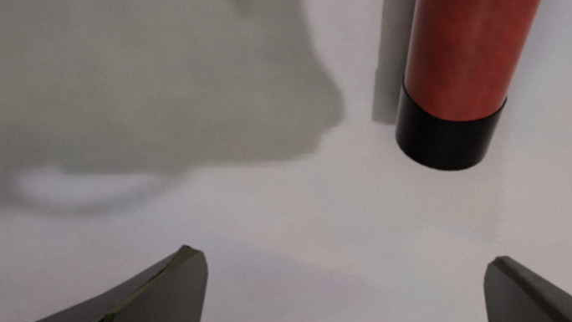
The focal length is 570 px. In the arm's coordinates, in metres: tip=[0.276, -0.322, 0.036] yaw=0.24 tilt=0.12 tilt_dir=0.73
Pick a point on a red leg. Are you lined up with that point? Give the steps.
Red leg: pixel (472, 5)
Going straight down, the gripper lands at: (320, 61)
Offset right in the image ≈ 0.039 m
Offset up in the image ≈ 0.039 m
Image right, in the arm's axes = (cos(yaw), sin(yaw)) = (cos(0.24), sin(0.24)) = (0.971, 0.238)
Image up, in the arm's axes = (-sin(yaw), cos(yaw)) = (-0.238, 0.971)
Move = offset right · image right + offset up · image up = 0.039 · (0.971, 0.238) + 0.039 · (-0.238, 0.971) = (0.029, 0.047) m
Target = tip + move = (0.276, -0.322) + (0.029, 0.047) = (0.305, -0.275) m
Distance to move = √(0.029² + 0.047²) = 0.055 m
Lined up (within 0.02 m)? 0.055 ≥ 0.02, so no
